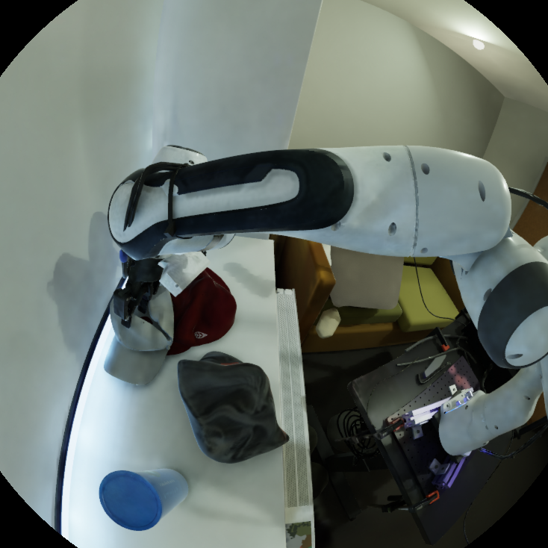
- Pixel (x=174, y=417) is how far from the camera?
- roughly 370 millimeters
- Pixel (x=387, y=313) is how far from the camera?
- roughly 1225 millimeters
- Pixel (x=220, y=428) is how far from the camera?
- roughly 292 millimeters
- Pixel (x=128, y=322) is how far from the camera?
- roughly 386 millimeters
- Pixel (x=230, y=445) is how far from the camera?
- roughly 287 millimeters
